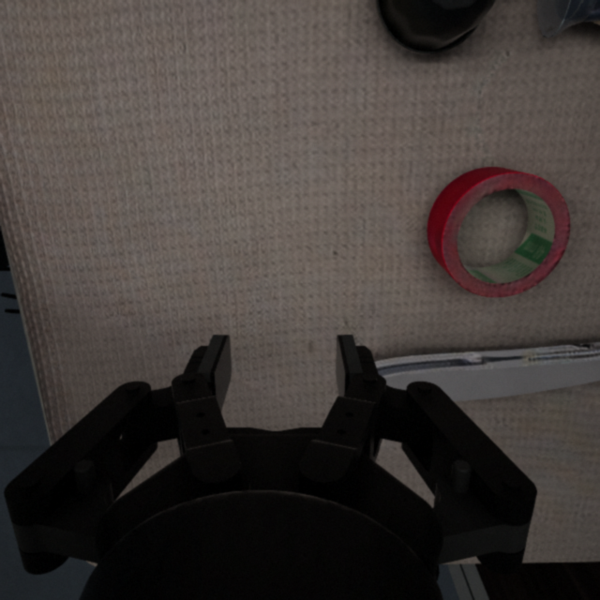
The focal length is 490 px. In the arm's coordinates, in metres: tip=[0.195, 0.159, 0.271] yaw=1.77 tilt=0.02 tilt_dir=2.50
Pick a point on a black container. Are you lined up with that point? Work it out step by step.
Black container: at (399, 44)
Going straight down, the gripper lands at: (288, 240)
Error right in the picture: about 0.082 m
Error up in the picture: about 0.151 m
Picture right, in the arm's axes = (cos(yaw), sin(yaw)) = (cos(1.77), sin(1.77)) = (-0.198, 0.980)
Picture up, in the arm's axes = (-sin(yaw), cos(yaw)) = (-0.980, -0.198)
Move = error right * picture right + error up * picture up = 0.082 * (-0.198, 0.980) + 0.151 * (-0.980, -0.198) = (-0.164, 0.050) m
New position = tip + move = (0.195, 0.159) + (-0.164, 0.050) = (0.031, 0.209) m
Length of the move = sqrt((-0.164)^2 + 0.050^2) = 0.171 m
Lined up (within 0.02 m)? 0.171 >= 0.02, so no
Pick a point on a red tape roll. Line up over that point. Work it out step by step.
Red tape roll: at (528, 266)
Going straight down, the gripper lands at: (288, 240)
Error right in the picture: about 0.196 m
Error up in the picture: about -0.013 m
Picture right, in the arm's axes = (cos(yaw), sin(yaw)) = (cos(1.77), sin(1.77)) = (-0.198, 0.980)
Picture up, in the arm's axes = (-sin(yaw), cos(yaw)) = (-0.980, -0.198)
Move = error right * picture right + error up * picture up = 0.196 * (-0.198, 0.980) + (-0.013) * (-0.980, -0.198) = (-0.026, 0.195) m
New position = tip + move = (0.195, 0.159) + (-0.026, 0.195) = (0.169, 0.354) m
Length of the move = sqrt((-0.026)^2 + 0.195^2) = 0.197 m
Lined up already (within 0.02 m)? 0.197 >= 0.02, so no
